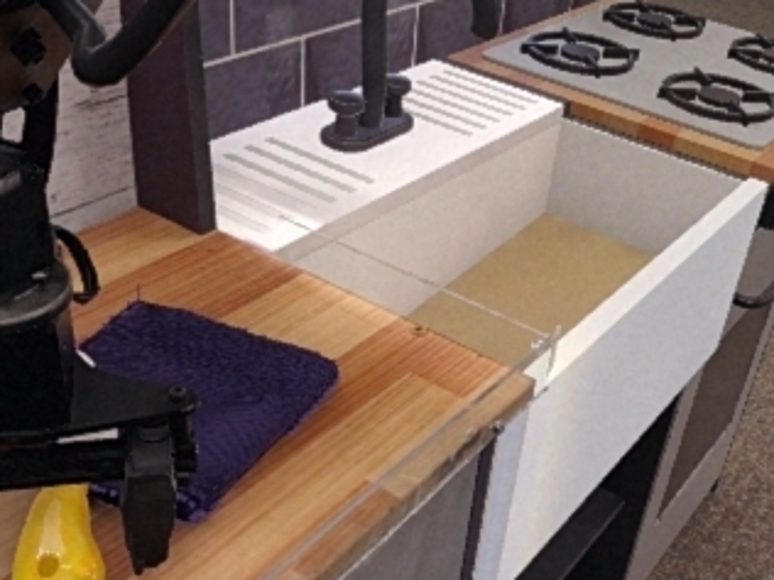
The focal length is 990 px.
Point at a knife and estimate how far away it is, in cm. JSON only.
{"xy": [52, 578], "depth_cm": 30.9}
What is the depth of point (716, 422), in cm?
103.9
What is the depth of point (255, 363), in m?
0.413
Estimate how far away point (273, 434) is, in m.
0.385
